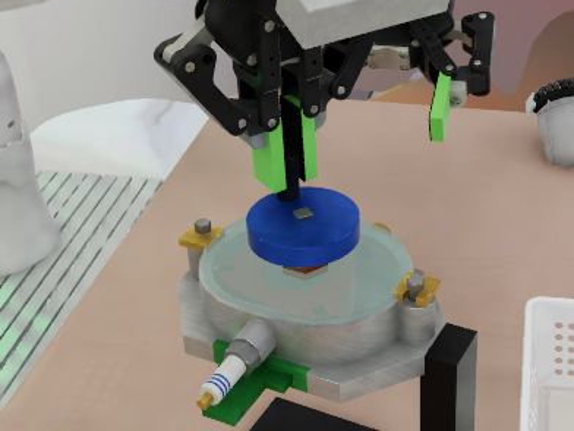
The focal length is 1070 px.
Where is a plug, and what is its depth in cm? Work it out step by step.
Position in the image: (242, 367)
Opposite edges: (200, 408), (250, 346)
Apparent size = √((250 − 200)² + (408 − 346)²) = 80 px
True size ≈ 4.3 cm
Distance from the camera = focal length × true size ÷ apparent size = 1070 × 4.3 ÷ 80 = 57.5 cm
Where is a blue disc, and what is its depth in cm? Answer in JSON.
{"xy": [312, 249], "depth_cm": 57.5}
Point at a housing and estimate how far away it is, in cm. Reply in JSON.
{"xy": [283, 333], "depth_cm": 57.6}
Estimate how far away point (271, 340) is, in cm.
57.5
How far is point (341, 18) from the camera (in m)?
0.449
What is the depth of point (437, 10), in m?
0.479
